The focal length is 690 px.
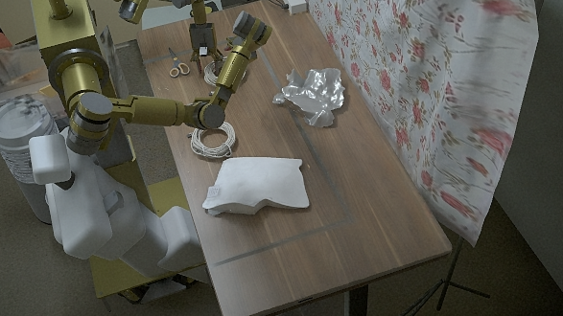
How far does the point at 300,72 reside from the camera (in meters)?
2.709

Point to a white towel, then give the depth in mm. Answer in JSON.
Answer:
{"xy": [252, 185], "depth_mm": 2274}

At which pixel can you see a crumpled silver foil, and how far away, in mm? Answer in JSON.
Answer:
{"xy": [316, 105], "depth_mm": 2535}

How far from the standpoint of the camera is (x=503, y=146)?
74.84 inches

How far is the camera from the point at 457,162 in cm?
205.9

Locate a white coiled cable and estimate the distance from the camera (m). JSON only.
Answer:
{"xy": [197, 141], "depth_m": 2.490}

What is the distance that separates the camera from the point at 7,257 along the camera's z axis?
328.0 cm

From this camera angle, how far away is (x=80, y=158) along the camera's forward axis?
2462 millimetres

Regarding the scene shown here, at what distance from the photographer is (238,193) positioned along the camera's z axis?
225.1 centimetres

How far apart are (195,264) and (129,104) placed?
3.586 ft

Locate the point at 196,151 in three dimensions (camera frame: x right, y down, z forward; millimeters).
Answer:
(-306, -22, 2461)

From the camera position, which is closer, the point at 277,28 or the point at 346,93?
the point at 346,93

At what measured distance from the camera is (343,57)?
2676 mm

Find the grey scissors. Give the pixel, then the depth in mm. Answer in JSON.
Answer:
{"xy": [177, 66], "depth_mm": 2759}

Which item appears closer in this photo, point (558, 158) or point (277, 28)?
point (558, 158)

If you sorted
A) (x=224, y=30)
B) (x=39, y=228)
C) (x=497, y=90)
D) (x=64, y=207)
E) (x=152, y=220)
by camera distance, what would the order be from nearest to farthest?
1. (x=497, y=90)
2. (x=64, y=207)
3. (x=152, y=220)
4. (x=224, y=30)
5. (x=39, y=228)

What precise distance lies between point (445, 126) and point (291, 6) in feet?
3.798

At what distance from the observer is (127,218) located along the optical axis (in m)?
2.471

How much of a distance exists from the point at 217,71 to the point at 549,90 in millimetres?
1279

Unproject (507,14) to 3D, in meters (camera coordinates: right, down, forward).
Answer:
(0.545, -0.345, 1.650)

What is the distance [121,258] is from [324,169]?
0.894m
